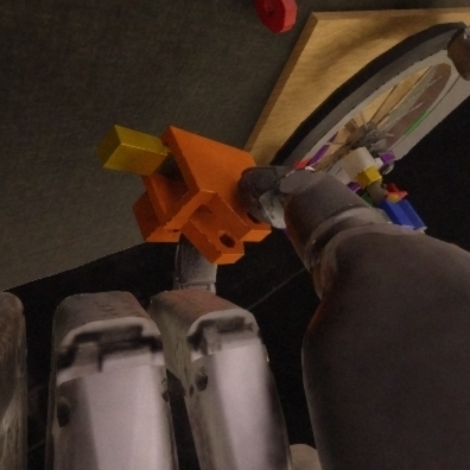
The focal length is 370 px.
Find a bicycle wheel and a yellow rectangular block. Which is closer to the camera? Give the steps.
Bicycle wheel: pixel (338, 82), depth ≈ 34.0 cm
Yellow rectangular block: pixel (121, 146), depth ≈ 11.3 cm
Comparison: 11.3 < 34.0
Answer: yellow rectangular block
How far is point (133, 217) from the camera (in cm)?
33.2
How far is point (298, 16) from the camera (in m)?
0.242
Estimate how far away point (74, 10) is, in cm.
15.1
